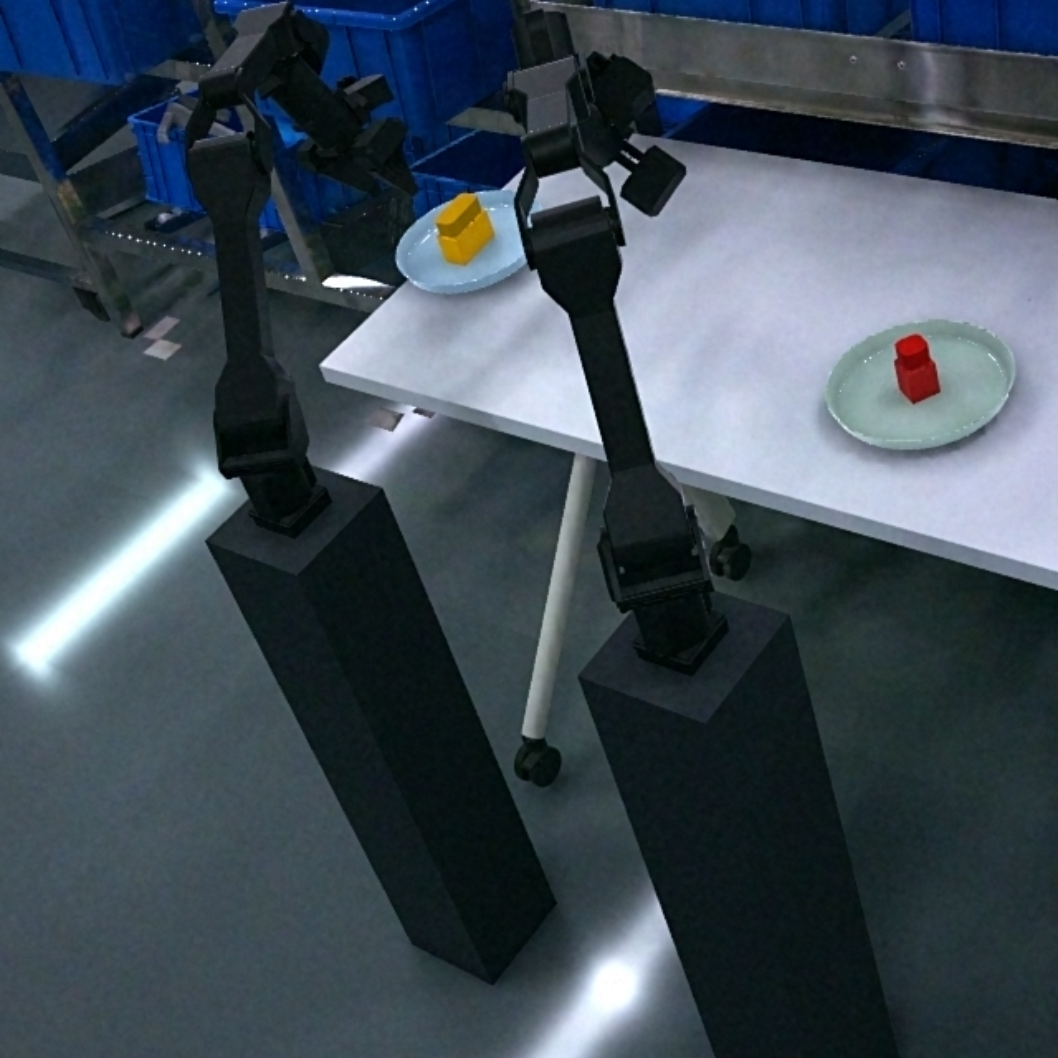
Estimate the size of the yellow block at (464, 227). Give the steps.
Real size ≈ 7.1 cm
Edge pixels: (441, 251), (484, 208)
Size in the image = √((484 - 441)² + (251 - 208)²) = 61 px
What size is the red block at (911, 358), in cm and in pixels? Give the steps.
Real size ≈ 6.5 cm
Edge pixels: (904, 337), (925, 399)
Size in the image = √((925 - 904)² + (399 - 337)²) = 65 px
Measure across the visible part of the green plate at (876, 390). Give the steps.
Real size ≈ 18.0 cm
Edge pixels: (825, 384), (1013, 384)
Size in the image = 1013 - 825 = 188 px
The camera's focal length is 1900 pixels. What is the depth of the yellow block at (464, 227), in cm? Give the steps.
Distance from the camera = focal length · real size / size in the image = 1900 · 7.1 / 61 = 221.1 cm
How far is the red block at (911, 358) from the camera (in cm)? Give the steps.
Distance from the camera = focal length · real size / size in the image = 1900 · 6.5 / 65 = 190.0 cm
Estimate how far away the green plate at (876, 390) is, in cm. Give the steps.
Distance from the camera = focal length · real size / size in the image = 1900 · 18.0 / 188 = 181.9 cm
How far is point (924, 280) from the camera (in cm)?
198.1
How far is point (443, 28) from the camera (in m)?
2.543
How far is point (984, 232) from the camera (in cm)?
201.3
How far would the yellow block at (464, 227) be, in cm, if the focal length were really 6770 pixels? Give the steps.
Distance from the camera = focal length · real size / size in the image = 6770 · 7.1 / 61 = 788.0 cm
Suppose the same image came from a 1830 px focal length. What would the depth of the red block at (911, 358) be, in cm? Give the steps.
Distance from the camera = focal length · real size / size in the image = 1830 · 6.5 / 65 = 183.0 cm
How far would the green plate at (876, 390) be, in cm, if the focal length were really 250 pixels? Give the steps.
Distance from the camera = focal length · real size / size in the image = 250 · 18.0 / 188 = 23.9 cm
